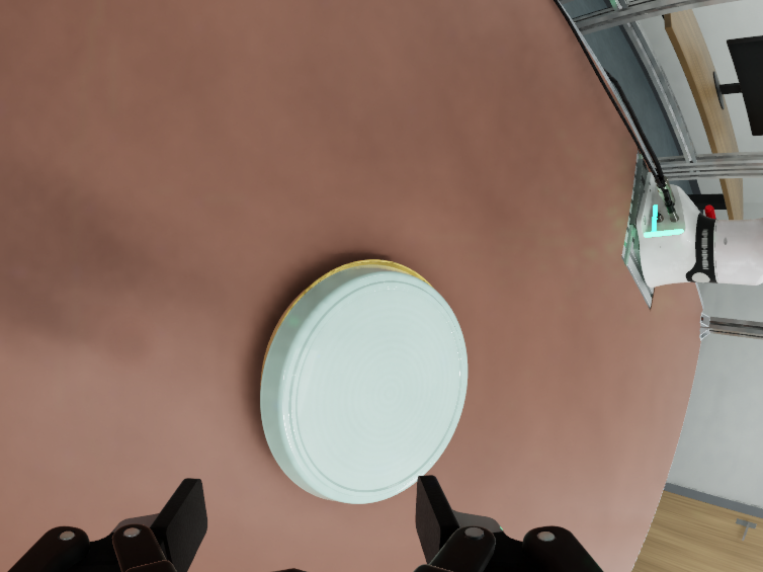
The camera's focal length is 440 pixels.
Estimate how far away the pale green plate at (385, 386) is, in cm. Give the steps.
Actual size ≈ 17.0 cm
Edges: (326, 499), (402, 270)
Apparent size = √((402 - 326)² + (499 - 270)²) = 241 px
Depth = focal length × actual size / apparent size = 440 × 17.0 / 241 = 31.0 cm
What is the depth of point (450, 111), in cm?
37.7
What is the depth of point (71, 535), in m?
0.095
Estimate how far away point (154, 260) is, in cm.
25.3
